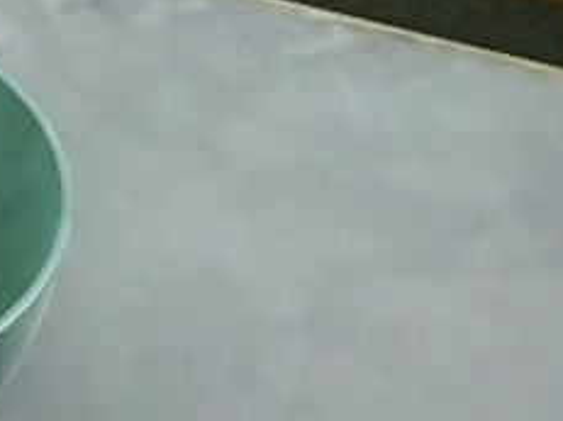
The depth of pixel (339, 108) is 80.0 centimetres.
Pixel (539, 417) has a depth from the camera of 71.2 centimetres.
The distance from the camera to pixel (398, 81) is 81.4 centimetres.
